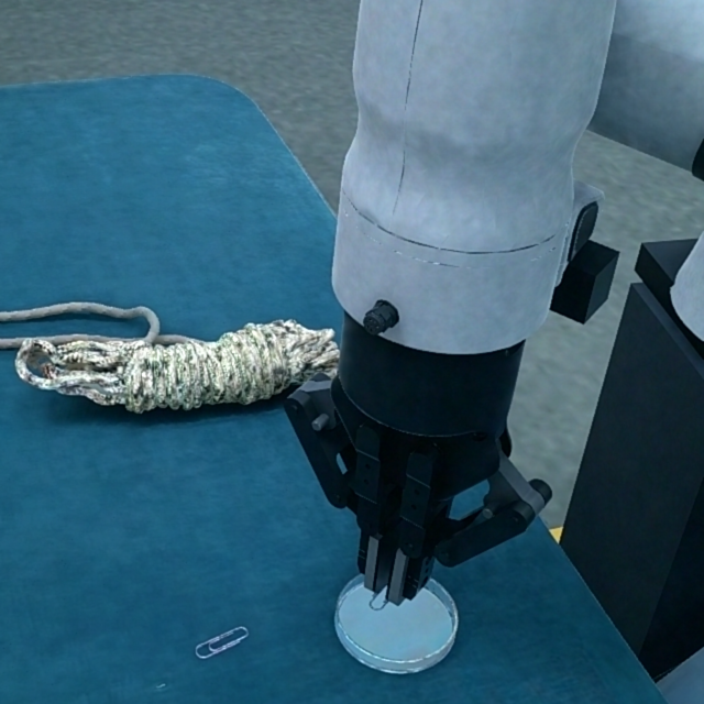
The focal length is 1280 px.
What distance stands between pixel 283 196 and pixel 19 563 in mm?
394

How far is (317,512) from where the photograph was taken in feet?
2.265

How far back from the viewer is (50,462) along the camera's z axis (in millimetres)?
701

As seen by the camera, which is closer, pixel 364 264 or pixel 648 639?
pixel 364 264

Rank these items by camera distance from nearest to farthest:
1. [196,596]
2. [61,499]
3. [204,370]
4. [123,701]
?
[123,701], [196,596], [61,499], [204,370]

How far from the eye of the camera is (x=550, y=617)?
0.647m

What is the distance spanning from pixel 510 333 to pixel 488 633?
21.3 cm

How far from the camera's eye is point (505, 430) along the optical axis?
536mm

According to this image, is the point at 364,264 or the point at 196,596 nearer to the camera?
the point at 364,264

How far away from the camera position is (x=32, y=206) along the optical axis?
0.903m

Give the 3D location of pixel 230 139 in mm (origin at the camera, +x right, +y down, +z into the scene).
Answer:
(-96, -168, 1007)

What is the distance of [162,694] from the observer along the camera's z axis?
58.8 centimetres

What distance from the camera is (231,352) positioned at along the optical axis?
0.738 meters

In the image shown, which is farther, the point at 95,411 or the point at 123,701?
the point at 95,411

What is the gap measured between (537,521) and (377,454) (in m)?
0.182

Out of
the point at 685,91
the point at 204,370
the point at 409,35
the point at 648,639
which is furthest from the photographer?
the point at 648,639

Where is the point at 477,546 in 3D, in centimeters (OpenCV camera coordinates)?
(5.5, 8.4, 55.4)

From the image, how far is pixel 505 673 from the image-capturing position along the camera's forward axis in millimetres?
616

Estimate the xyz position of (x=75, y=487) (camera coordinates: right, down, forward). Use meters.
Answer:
(-0.149, 0.073, 0.687)

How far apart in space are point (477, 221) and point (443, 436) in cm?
10.5

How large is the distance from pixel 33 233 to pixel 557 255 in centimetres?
49.8

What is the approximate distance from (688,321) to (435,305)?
41.4 centimetres

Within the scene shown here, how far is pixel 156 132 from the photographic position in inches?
39.53
